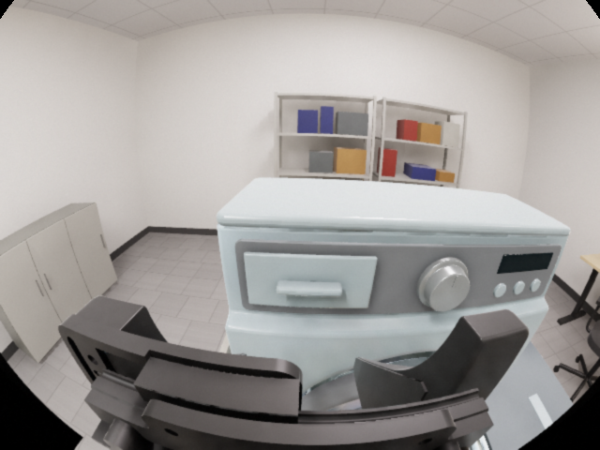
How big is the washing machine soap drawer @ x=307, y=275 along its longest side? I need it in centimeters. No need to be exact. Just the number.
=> 10
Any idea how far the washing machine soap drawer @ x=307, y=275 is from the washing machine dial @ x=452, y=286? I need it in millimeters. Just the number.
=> 117
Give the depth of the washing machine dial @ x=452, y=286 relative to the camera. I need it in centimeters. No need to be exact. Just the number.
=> 17
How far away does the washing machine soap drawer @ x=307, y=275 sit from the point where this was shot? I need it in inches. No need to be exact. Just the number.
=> 7
